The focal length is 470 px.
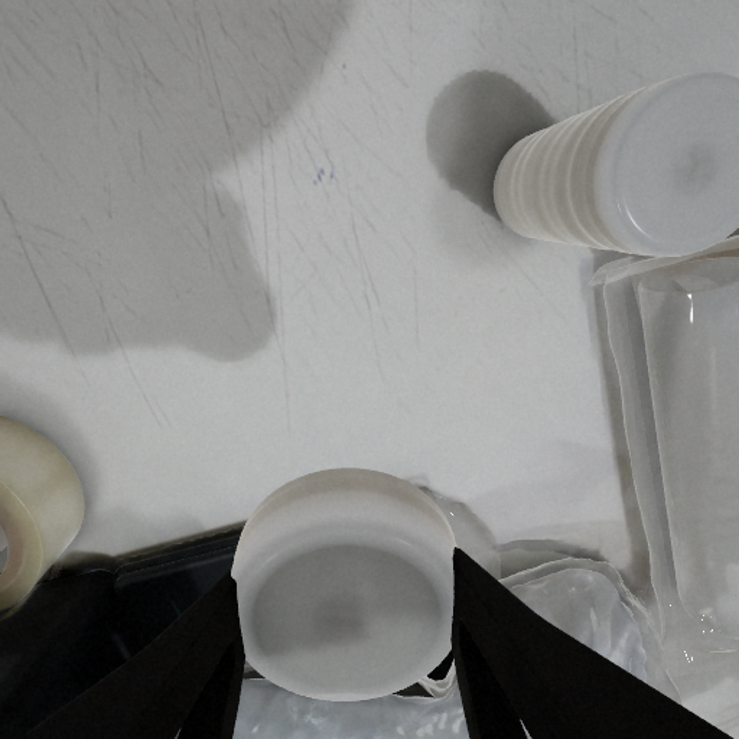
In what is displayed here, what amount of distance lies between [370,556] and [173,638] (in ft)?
0.12

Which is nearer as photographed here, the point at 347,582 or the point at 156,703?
the point at 156,703

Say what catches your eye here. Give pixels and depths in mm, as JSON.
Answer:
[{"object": "white cup", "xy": [326, 536], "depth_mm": 92}]

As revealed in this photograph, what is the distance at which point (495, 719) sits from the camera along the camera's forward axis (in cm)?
8.4

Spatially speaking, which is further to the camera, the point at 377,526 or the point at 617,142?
the point at 617,142

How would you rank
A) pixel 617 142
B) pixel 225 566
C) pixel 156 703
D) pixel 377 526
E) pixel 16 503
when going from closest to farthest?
pixel 156 703 → pixel 377 526 → pixel 617 142 → pixel 16 503 → pixel 225 566

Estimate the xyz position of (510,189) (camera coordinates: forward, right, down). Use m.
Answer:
(0.227, 0.068, -0.087)

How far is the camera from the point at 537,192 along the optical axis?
0.637 ft

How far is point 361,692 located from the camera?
106 mm

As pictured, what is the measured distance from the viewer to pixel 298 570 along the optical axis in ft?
0.31

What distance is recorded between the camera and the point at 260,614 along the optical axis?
0.321 feet

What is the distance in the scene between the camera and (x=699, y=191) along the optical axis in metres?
0.14

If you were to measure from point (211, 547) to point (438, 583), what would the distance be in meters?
0.25

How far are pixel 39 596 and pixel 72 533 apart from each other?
0.181 ft

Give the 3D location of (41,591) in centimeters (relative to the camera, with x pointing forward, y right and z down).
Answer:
(31.4, -21.9, 14.8)

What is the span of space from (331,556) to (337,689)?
0.04m

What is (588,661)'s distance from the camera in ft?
0.20

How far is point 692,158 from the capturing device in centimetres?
14.0
